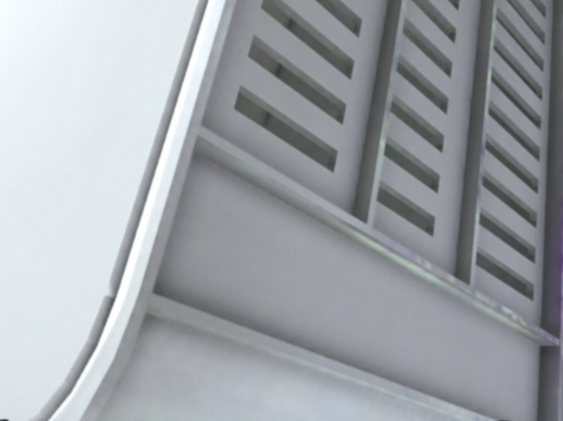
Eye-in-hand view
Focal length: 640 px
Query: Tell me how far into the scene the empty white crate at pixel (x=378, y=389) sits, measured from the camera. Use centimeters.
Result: About 22.3 centimeters
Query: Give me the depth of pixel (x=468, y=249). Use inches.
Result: About 10.9 inches
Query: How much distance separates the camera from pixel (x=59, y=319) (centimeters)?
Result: About 18.3 centimeters
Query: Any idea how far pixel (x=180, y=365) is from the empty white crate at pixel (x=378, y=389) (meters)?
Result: About 0.078 meters
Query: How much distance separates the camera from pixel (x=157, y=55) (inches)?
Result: About 8.3 inches
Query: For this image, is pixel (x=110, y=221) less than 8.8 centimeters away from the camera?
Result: No
